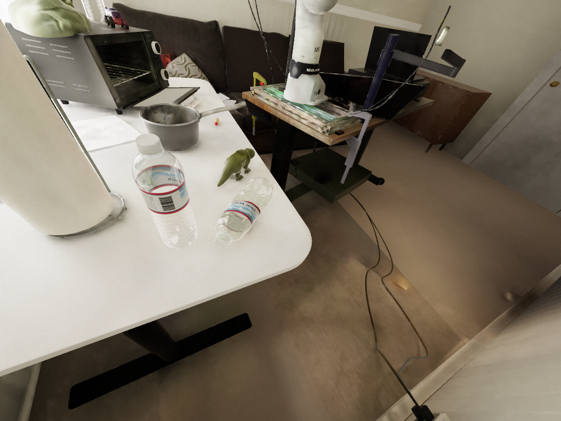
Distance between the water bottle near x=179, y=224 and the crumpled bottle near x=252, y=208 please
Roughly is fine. 13 cm
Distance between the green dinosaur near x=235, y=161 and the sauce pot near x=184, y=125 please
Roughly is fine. 19 cm
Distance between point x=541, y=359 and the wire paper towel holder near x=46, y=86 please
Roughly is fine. 144 cm
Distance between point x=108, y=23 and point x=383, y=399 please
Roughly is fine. 176 cm
